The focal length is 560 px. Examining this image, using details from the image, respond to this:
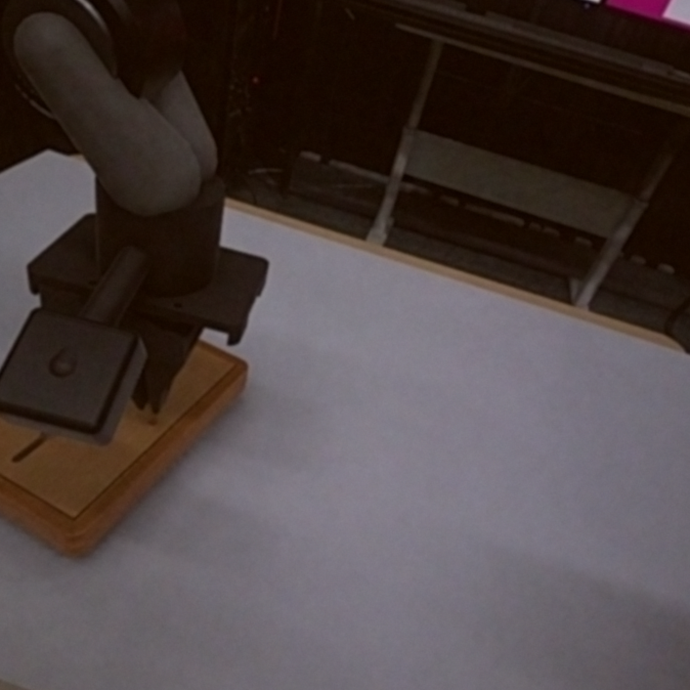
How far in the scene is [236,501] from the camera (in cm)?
36.1

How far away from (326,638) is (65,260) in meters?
0.239

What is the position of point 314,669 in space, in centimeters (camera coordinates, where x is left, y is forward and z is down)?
(1.6, 29.7, 17.0)

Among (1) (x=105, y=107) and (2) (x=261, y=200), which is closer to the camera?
(1) (x=105, y=107)

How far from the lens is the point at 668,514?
0.442 meters

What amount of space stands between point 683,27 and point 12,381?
70.48 inches

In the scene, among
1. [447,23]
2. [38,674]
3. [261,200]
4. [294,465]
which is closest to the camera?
[38,674]

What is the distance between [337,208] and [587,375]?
1681 mm

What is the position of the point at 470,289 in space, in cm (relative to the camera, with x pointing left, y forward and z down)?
(-14.2, 63.8, -6.3)

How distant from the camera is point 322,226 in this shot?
2002mm

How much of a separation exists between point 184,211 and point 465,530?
28.0cm

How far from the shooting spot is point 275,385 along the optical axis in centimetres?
44.8

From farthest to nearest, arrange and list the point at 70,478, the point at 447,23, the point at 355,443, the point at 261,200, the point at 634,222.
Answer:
the point at 261,200 → the point at 634,222 → the point at 447,23 → the point at 355,443 → the point at 70,478

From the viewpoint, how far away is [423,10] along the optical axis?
1.063 m

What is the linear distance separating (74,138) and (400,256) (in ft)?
1.728

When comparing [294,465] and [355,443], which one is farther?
[355,443]

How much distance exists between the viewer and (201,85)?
167.7 centimetres

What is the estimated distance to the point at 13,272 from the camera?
47.8cm

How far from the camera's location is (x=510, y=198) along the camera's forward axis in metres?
1.868

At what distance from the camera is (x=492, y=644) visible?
33.0 centimetres

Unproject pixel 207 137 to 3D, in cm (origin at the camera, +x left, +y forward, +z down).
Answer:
(6.2, 25.1, -9.4)

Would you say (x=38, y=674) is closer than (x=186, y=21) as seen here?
Yes

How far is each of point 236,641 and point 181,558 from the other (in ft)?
0.184
